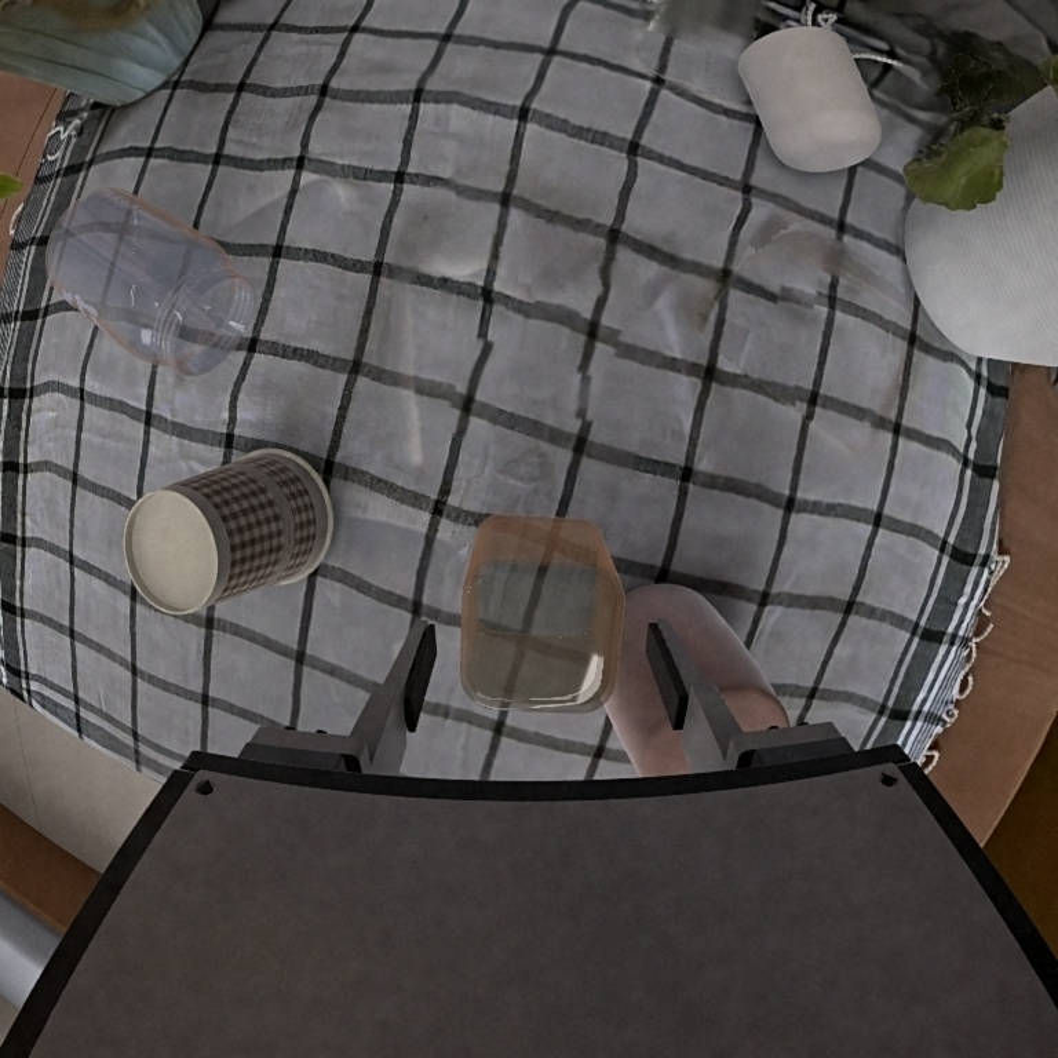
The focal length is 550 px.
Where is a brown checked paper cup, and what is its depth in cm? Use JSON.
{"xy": [203, 561], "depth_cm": 18.3}
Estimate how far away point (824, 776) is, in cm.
8.8
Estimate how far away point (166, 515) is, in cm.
18.0
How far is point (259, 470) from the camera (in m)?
0.230
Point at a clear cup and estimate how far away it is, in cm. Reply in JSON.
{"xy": [95, 243], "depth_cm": 18.0}
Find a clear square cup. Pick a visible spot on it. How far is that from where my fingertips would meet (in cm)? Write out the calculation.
Where the fingertips would meet: at (542, 638), depth ≈ 18.7 cm
Clear square cup: at (521, 564), depth ≈ 18.3 cm
Forward = object depth − fingertip depth = 18.3 − 18.7 = -0.4 cm
Right of the fingertips ≈ -0.7 cm
Down from the fingertips ≈ -2.6 cm
Straight-line distance = √(forward² + right² + down²) = √((-0.4)² + (-0.7)² + (-2.6)²) = 2.7 cm
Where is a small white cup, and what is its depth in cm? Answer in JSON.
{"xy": [814, 92], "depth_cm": 17.8}
